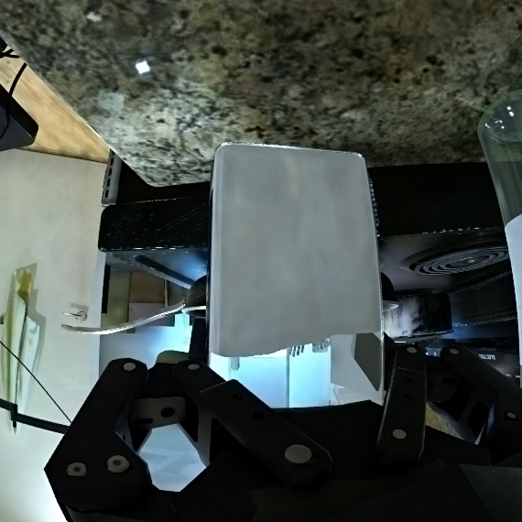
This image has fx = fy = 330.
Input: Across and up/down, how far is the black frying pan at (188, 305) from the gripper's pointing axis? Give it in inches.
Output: 2.6 inches left / 2.5 inches down
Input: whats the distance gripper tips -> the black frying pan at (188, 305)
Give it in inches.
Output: 8.3 inches
